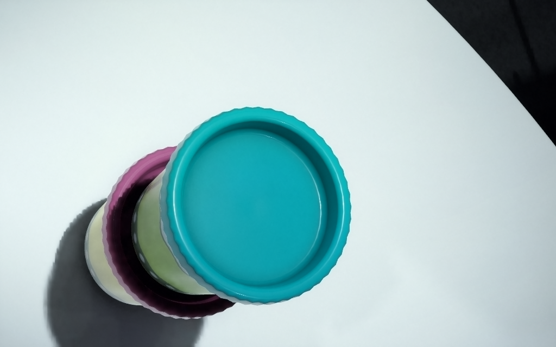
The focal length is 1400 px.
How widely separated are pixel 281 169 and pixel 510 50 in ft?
3.407

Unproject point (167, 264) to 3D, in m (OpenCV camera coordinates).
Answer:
(-0.030, 0.024, 0.373)

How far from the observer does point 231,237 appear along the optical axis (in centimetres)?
35.8

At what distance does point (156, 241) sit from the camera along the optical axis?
1.215 ft

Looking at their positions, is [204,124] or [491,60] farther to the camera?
[491,60]

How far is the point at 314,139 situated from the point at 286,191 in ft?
0.051

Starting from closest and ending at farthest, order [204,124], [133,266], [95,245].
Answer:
[204,124] → [133,266] → [95,245]

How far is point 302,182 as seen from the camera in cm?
36.9

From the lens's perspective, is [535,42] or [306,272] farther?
[535,42]

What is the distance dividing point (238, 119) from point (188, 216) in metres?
0.028

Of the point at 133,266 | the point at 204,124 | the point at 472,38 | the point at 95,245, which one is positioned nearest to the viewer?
the point at 204,124

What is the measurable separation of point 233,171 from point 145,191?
0.042 meters

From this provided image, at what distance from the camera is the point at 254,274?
1.178ft

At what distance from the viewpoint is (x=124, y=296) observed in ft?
1.426

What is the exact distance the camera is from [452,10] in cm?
135.6

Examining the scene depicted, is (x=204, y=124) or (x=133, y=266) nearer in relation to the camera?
(x=204, y=124)

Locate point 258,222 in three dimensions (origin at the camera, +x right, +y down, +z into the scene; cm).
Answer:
(-0.5, 1.3, 36.2)

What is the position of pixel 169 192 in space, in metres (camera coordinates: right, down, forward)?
(-0.027, 0.005, 0.346)

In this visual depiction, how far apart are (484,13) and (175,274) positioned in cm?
103.7

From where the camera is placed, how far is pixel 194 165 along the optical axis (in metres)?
0.357

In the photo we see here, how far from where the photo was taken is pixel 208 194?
0.358 m

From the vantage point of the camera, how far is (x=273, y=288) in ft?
1.159

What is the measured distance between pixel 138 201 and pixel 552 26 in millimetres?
1057
